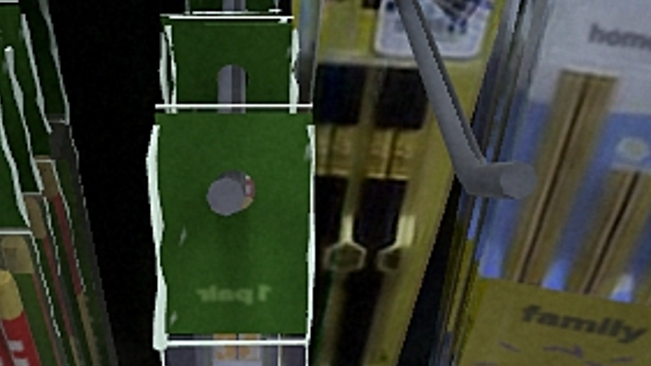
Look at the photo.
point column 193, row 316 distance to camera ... 0.116 m
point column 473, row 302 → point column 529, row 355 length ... 0.033 m
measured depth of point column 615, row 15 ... 0.214 m
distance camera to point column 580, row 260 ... 0.260 m
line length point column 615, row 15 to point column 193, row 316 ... 0.154 m
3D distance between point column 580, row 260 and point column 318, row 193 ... 0.095 m
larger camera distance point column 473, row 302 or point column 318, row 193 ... Point column 473, row 302
